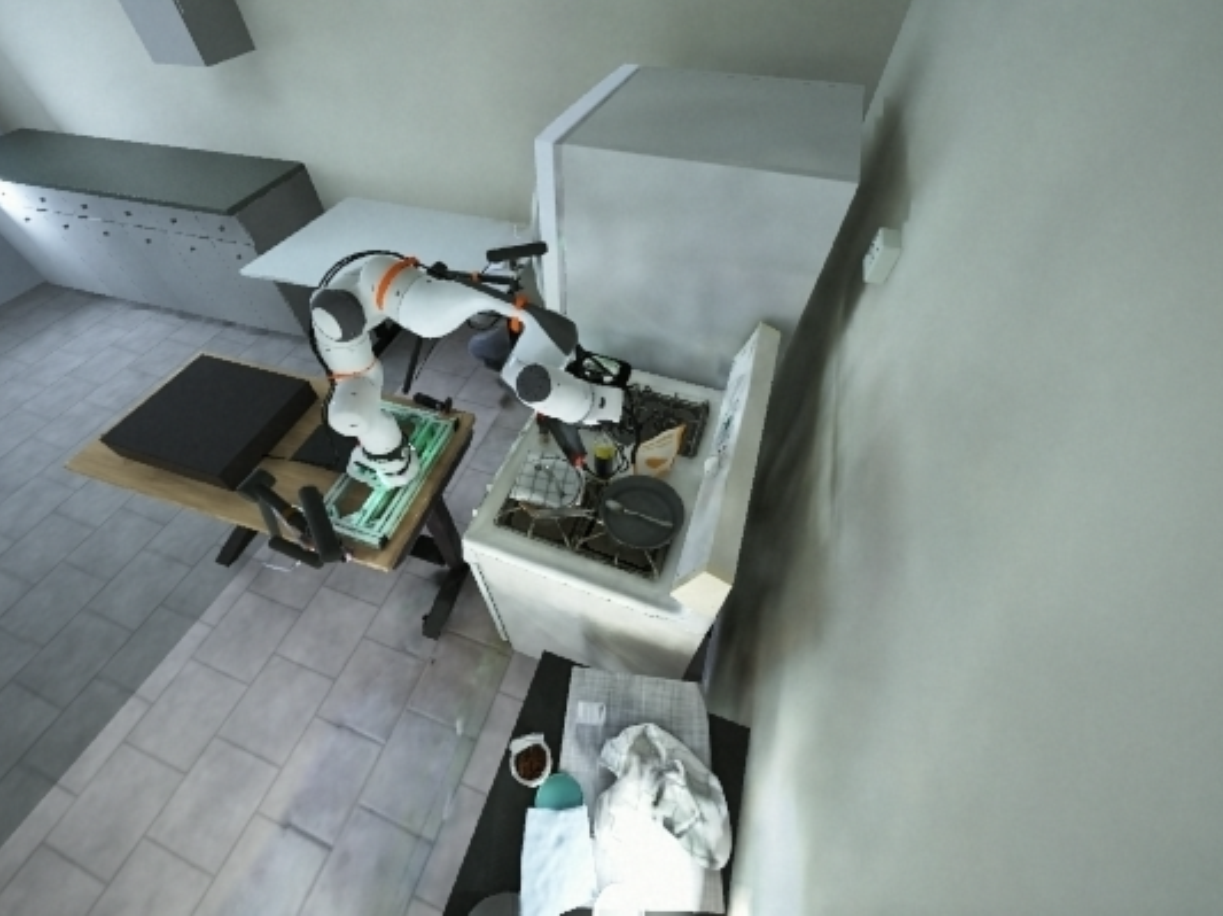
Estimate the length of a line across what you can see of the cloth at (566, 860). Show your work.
Real size ≈ 14.1 cm
Endpoints: (520, 860), (593, 860)
Size in the image = 593 - 520 = 73 px
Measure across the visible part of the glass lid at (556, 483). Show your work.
Real size ≈ 14.7 cm
Endpoints: (525, 483), (582, 483)
Size in the image = 582 - 525 = 57 px
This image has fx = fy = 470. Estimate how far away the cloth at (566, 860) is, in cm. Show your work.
Distance = focal length · real size / size in the image = 470 · 14.1 / 73 = 90.8 cm
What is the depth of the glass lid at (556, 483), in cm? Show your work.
Distance = focal length · real size / size in the image = 470 · 14.7 / 57 = 121.2 cm
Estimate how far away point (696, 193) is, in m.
1.112
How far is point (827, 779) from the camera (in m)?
0.658
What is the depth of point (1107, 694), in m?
0.313
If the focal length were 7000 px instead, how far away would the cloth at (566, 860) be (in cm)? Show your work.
Distance = focal length · real size / size in the image = 7000 · 14.1 / 73 = 1352.1 cm
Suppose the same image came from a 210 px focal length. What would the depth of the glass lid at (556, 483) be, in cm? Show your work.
Distance = focal length · real size / size in the image = 210 · 14.7 / 57 = 54.2 cm
